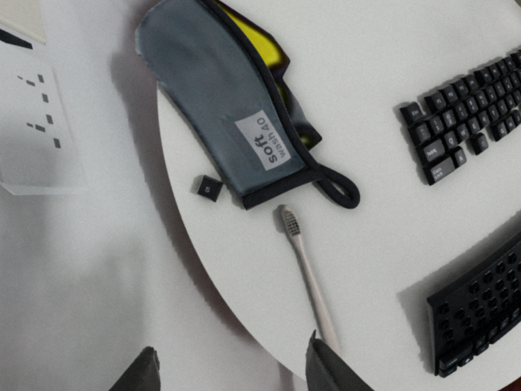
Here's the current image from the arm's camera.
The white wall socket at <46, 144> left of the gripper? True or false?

True.

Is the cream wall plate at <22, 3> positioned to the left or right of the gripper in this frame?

Left.

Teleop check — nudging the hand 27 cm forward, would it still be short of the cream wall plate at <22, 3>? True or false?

False.

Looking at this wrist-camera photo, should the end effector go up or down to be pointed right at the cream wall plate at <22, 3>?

Up.

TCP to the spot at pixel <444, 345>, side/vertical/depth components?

21.8 cm to the right / 12.8 cm down / 6.6 cm forward.

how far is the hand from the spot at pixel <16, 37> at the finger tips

25.3 cm.

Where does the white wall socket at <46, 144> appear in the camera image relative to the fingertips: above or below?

Above.

